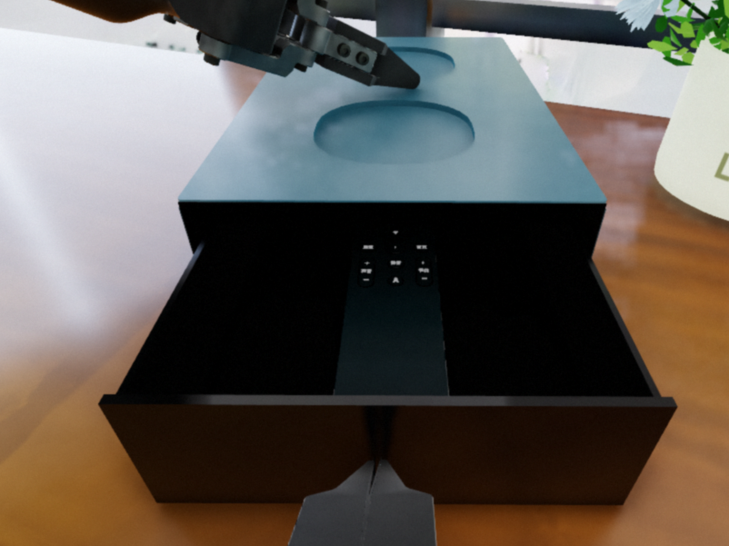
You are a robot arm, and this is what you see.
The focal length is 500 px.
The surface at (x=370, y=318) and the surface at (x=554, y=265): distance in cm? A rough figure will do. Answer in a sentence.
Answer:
The distance separating the surface at (x=370, y=318) and the surface at (x=554, y=265) is roughly 8 cm.
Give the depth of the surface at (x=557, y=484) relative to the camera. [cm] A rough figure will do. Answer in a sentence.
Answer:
The depth at the surface at (x=557, y=484) is 14 cm.
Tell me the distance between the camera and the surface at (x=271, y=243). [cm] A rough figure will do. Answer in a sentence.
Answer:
Along the camera's viewing axis, the surface at (x=271, y=243) is 26 cm out.
